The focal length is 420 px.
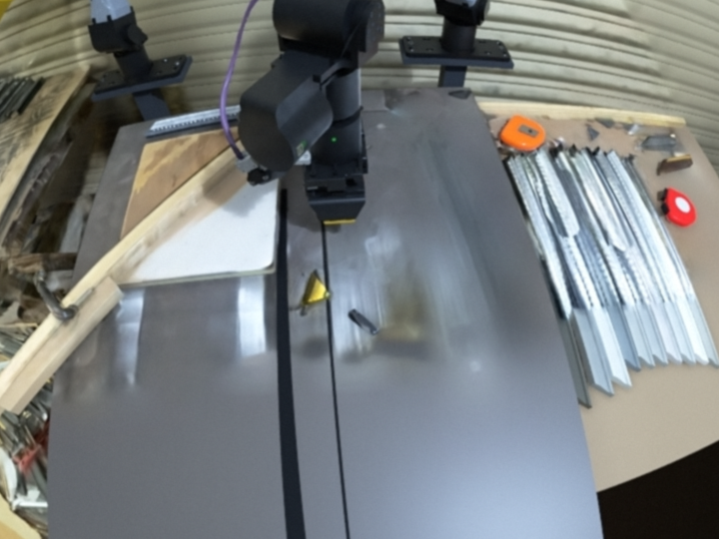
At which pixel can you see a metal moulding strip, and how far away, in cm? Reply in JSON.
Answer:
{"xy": [662, 320], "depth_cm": 46.2}

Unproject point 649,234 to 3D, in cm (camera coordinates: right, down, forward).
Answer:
(43.8, -5.6, 52.6)

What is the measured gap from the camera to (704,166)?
2.078ft

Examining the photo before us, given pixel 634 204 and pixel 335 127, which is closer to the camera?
pixel 335 127

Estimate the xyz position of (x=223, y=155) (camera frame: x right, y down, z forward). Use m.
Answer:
(-0.186, -0.156, 0.536)

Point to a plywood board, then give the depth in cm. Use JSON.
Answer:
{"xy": [170, 199], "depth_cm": 50.0}

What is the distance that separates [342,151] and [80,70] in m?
1.02

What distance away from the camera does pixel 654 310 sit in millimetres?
467

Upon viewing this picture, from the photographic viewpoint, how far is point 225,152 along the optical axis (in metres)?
0.54

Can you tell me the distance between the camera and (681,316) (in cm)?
46.1

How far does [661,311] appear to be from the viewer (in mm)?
470

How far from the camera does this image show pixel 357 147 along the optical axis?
1.356ft

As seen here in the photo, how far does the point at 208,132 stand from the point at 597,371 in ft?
2.08

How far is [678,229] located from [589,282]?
9.85 inches

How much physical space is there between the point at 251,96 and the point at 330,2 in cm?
9.3

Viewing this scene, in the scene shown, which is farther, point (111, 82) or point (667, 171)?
point (111, 82)

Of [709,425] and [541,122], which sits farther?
[541,122]

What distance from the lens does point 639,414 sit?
413 millimetres

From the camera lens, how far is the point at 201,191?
515 mm
